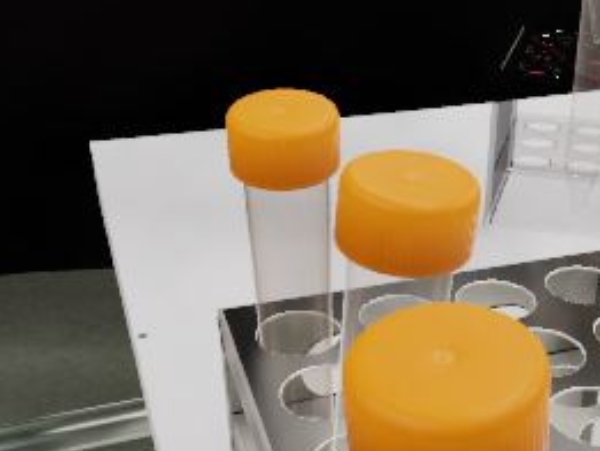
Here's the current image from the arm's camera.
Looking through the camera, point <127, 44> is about 1.30 m away.
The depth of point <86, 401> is 1.46 m.
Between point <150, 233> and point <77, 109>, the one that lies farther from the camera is point <77, 109>.
